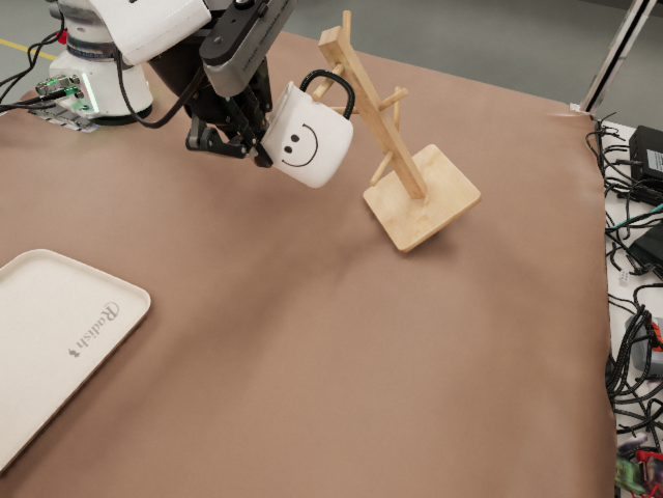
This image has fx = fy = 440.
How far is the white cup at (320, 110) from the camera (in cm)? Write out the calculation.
Physical span ~ 12.3 cm
Edges: (286, 173), (340, 76)
Span in the image = sqrt((340 - 286)**2 + (173 - 76)**2) = 111 px
Depth = focal length * physical span / span in the image = 440 * 12.3 / 111 = 48.8 cm
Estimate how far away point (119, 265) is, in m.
0.66
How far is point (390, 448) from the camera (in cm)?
50.2
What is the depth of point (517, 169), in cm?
95.3
